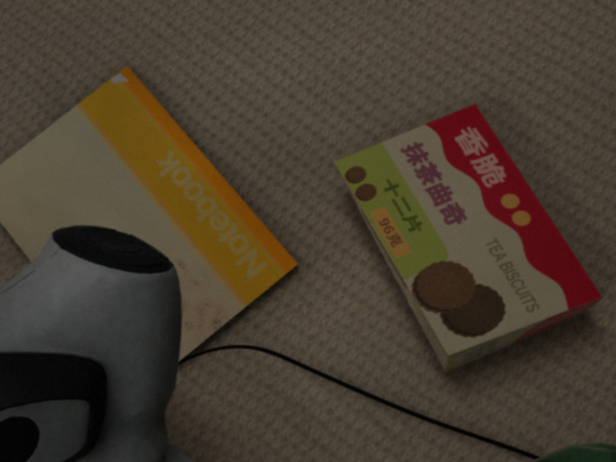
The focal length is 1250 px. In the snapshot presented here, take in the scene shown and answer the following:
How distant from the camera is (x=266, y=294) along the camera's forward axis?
921 millimetres

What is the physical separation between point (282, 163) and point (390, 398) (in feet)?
0.649

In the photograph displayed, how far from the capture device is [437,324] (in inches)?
33.27

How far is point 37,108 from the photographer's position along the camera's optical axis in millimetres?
989

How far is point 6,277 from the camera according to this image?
949 mm

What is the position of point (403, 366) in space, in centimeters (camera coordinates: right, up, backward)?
(6.8, -9.7, -89.3)

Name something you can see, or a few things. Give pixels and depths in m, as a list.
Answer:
- black cable (268, 351): 0.906 m

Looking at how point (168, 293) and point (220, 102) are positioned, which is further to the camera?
point (220, 102)

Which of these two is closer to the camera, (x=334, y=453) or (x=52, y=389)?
(x=52, y=389)

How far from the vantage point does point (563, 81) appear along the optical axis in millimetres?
945

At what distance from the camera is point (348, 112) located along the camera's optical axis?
95.7cm

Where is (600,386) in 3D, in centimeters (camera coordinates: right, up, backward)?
(20.4, -10.9, -87.3)

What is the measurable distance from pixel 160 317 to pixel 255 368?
0.222m

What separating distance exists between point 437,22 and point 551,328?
256mm

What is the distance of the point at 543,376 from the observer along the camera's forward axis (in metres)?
0.880

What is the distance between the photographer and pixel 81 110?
0.974 meters

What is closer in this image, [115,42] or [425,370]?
[425,370]

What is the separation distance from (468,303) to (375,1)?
27.3 cm
